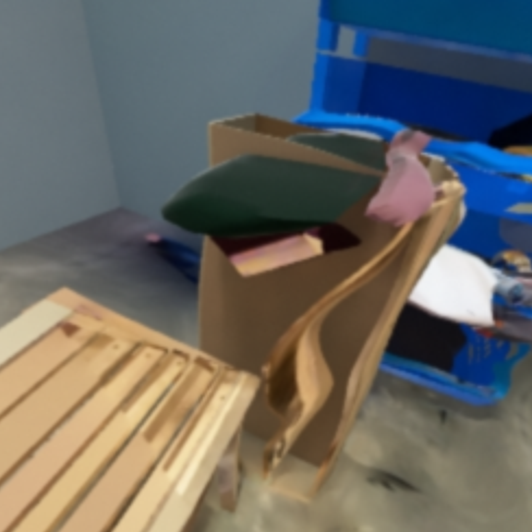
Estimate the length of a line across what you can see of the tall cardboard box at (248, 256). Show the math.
Actual size ≈ 27.2 cm
Endpoints: (161, 212), (392, 330)
Size in pixels = √((392 - 161)² + (330 - 212)²) = 259 px
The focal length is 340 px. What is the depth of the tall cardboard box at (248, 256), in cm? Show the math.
Depth = focal length · actual size / size in pixels = 340 · 27.2 / 259 = 35.7 cm
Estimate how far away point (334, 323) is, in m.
0.49
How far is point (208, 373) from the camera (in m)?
0.45
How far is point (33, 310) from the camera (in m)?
0.51
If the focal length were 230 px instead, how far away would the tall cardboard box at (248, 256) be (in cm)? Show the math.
Depth = focal length · actual size / size in pixels = 230 · 27.2 / 259 = 24.2 cm
